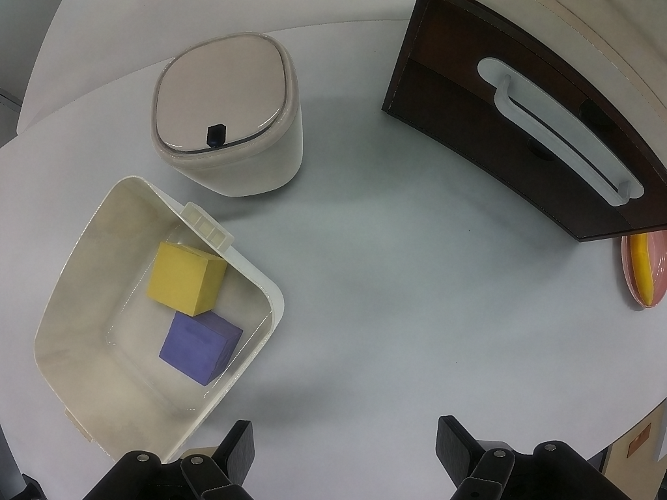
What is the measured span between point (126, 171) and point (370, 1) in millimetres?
457

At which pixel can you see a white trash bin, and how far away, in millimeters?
(228, 131), 213 millimeters

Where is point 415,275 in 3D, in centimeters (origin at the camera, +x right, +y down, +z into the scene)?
(9.6, 2.9, 34.8)

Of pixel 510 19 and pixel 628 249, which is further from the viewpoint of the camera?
pixel 628 249

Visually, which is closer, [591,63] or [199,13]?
[591,63]

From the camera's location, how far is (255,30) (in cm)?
37.2

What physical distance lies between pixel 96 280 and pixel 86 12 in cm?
66.5

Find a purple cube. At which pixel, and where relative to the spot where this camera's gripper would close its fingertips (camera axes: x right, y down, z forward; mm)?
[185,340], offset (-154, 2, 141)

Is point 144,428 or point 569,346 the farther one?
point 569,346

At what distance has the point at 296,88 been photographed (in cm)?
22.5

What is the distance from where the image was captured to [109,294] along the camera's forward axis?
0.969ft

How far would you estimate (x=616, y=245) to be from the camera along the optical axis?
35.7 centimetres

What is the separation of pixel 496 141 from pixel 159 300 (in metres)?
0.396

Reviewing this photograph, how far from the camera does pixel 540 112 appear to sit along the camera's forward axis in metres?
0.205

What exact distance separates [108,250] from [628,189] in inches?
20.24

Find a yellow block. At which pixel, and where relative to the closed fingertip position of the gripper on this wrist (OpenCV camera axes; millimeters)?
(174,274), offset (-165, -64, 144)

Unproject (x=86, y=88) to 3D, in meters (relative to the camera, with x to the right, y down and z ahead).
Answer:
(-0.438, -0.286, 0.363)

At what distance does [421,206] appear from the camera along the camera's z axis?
0.354 metres

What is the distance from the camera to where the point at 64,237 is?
342 mm

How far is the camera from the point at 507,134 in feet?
0.877

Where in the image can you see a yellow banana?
(642,269)
